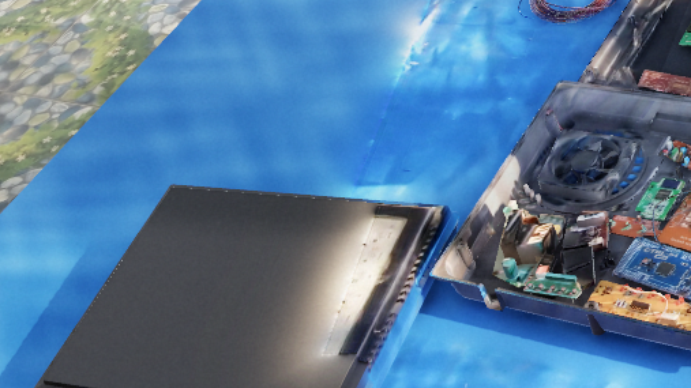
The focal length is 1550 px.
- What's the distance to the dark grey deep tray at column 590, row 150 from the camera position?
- 1.60 m
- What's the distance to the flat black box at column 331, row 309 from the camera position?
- 1.51 m
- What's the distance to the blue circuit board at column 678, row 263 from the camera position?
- 1.46 m
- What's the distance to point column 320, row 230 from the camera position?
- 1.60 m
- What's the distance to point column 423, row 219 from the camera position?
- 1.56 m
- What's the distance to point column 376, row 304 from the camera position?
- 1.50 m
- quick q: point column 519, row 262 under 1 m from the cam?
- no
